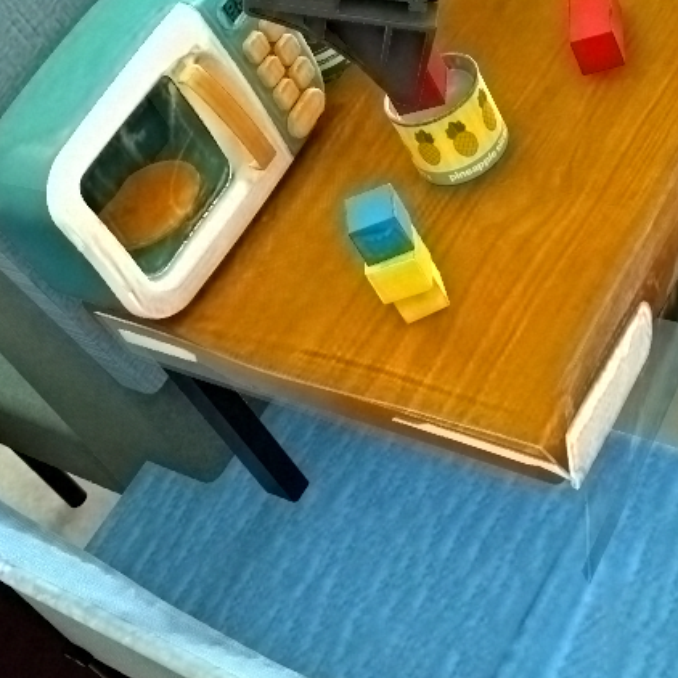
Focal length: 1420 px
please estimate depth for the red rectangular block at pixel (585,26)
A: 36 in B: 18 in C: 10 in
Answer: A
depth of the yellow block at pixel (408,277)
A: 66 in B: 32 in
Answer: B
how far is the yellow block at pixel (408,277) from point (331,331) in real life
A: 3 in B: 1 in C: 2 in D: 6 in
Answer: A
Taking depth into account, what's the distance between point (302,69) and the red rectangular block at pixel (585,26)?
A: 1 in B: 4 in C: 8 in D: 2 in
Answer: C
